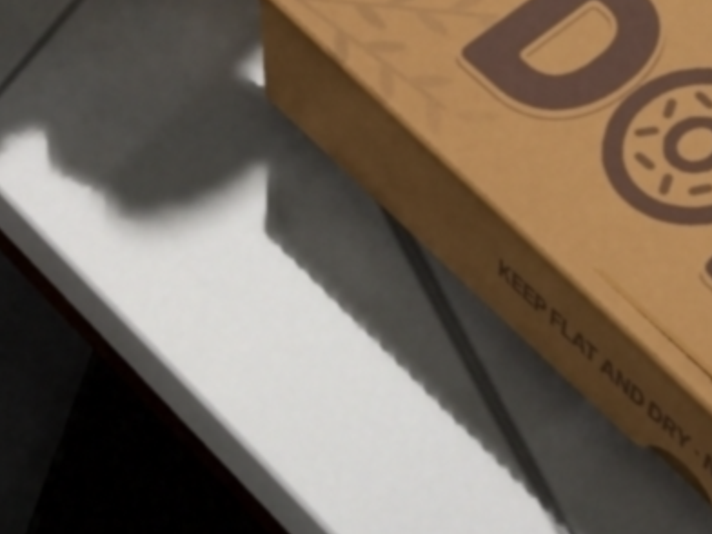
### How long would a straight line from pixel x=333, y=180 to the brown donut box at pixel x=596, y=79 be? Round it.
Somewhere around 0.08 m.

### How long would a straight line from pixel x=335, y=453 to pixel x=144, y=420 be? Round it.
Somewhere around 0.87 m.

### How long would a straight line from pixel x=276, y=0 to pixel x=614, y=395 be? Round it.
Somewhere around 0.12 m.

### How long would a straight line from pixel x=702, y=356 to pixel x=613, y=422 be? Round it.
Somewhere around 0.04 m.

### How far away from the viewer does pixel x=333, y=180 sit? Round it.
Somewhere near 0.41 m.

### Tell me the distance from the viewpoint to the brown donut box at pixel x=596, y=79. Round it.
Estimated at 0.36 m.

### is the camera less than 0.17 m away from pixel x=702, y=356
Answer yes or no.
no

